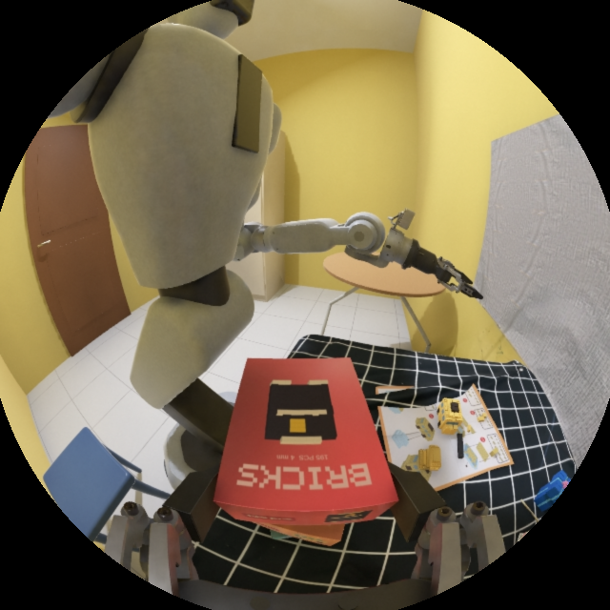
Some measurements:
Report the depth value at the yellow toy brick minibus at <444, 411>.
0.230 m

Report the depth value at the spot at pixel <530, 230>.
0.333 m

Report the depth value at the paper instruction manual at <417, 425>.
0.239 m

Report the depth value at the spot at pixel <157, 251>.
0.211 m

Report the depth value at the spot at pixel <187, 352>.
0.286 m

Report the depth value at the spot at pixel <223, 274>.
0.327 m

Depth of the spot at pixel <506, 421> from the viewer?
0.209 m

